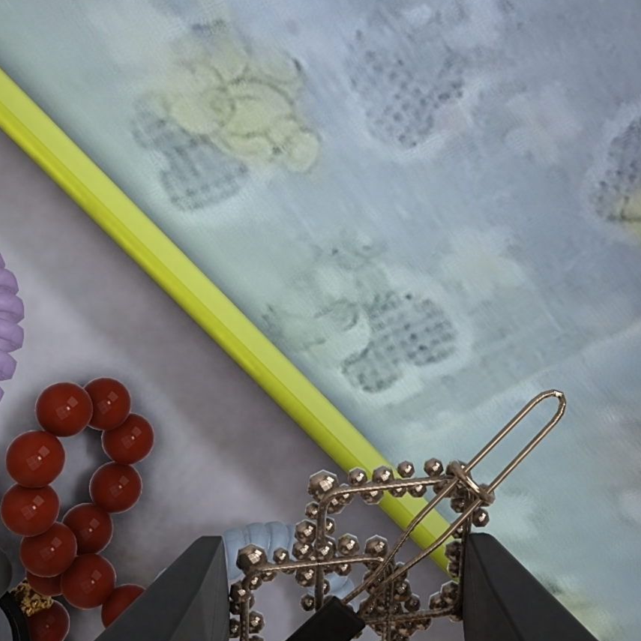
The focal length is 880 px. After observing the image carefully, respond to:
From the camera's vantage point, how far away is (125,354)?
185 millimetres

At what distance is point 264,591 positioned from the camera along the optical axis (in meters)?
0.195

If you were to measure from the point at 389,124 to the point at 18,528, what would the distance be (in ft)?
0.343

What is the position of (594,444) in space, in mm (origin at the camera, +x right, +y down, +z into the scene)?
(59, 27, 189)

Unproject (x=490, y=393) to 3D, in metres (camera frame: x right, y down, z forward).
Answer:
(0.036, 0.015, 0.187)

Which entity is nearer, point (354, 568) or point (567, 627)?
point (567, 627)

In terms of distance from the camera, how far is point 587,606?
19.6 cm

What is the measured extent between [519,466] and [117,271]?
95 mm

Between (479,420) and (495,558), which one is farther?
(479,420)

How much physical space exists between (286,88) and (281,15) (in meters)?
0.014

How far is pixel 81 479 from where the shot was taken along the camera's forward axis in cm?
19.1

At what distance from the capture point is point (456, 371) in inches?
7.33

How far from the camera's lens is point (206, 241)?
182 millimetres

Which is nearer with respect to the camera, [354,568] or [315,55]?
[315,55]

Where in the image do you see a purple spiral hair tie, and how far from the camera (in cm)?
[6,327], 17.0 cm

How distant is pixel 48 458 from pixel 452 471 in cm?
8.3

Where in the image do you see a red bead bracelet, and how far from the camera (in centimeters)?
[88,575], 17.1 centimeters

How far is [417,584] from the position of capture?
19.4 centimetres

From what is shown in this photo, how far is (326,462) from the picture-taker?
189 millimetres
